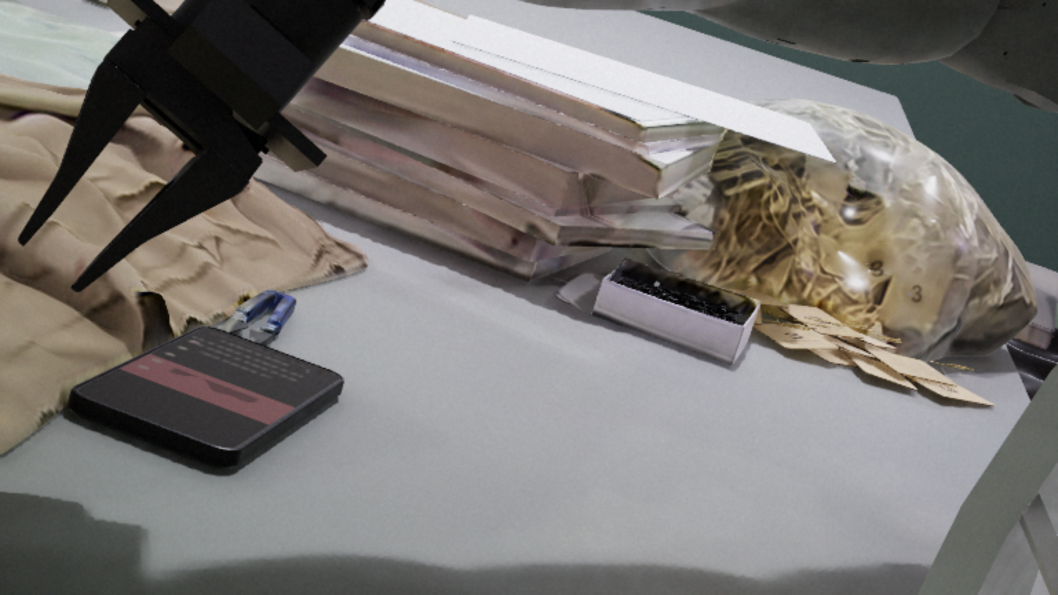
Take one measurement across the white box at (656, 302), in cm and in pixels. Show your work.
Physical size ~ 10.6 cm
Endpoints: (600, 284), (750, 334)
Size in the image = sqrt((750 - 600)**2 + (334 - 284)**2) = 158 px
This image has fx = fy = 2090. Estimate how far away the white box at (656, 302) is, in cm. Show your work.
Depth = focal length * physical size / size in the image = 2090 * 10.6 / 158 = 140.2 cm
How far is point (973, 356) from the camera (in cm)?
164.6
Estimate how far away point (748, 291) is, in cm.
155.4
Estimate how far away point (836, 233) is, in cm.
161.6
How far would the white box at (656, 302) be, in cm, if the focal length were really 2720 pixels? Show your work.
Depth = focal length * physical size / size in the image = 2720 * 10.6 / 158 = 182.5 cm
